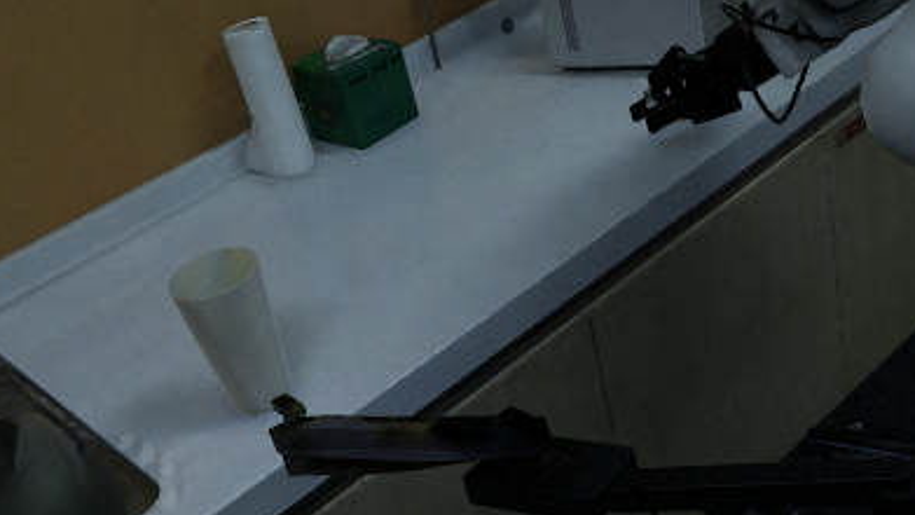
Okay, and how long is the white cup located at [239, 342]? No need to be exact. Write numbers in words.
sixteen centimetres
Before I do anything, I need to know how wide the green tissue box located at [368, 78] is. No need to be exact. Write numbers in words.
sixteen centimetres
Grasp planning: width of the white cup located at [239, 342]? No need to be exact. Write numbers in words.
seven centimetres
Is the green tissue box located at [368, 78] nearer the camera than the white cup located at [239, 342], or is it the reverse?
the white cup
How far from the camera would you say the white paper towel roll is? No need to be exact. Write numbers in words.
one hundred fifty-eight centimetres
